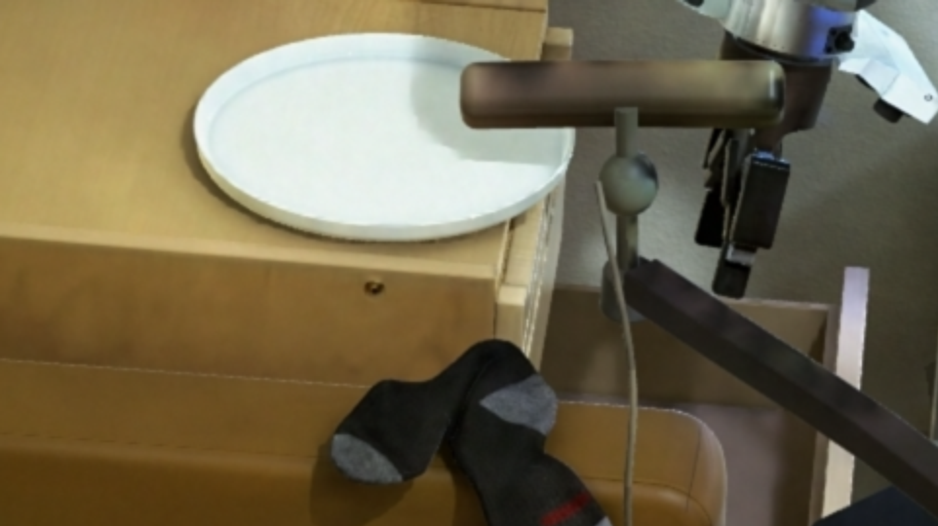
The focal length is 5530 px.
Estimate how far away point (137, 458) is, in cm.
359.2
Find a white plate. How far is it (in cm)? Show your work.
Location: (408, 160)
Edges: (195, 137), (575, 137)
Size in the image = 575 - 195 = 380 px
Real size ~ 26.3 cm
Distance = focal length * real size / size in the image = 5530 * 26.3 / 380 = 382.7 cm
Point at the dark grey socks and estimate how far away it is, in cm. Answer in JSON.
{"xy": [515, 400], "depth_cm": 358.9}
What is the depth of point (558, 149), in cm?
382.2
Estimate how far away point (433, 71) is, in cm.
390.8
